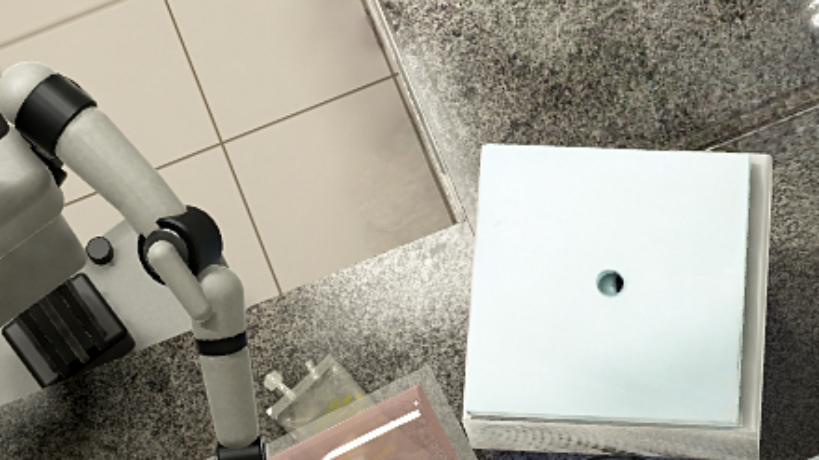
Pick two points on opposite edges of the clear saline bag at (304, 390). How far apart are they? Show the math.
Physical size ~ 11.5 cm
Edge pixels: (270, 408), (345, 370)
Size in the image = sqrt((345 - 270)**2 + (408 - 370)**2) = 84 px
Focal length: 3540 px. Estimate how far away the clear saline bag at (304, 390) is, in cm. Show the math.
Distance = focal length * physical size / size in the image = 3540 * 11.5 / 84 = 484.6 cm
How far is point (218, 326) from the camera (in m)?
4.311
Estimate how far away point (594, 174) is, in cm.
451.6
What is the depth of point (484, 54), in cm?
489.5
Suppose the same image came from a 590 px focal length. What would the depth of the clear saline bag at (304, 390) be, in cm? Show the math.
Distance = focal length * physical size / size in the image = 590 * 11.5 / 84 = 80.8 cm
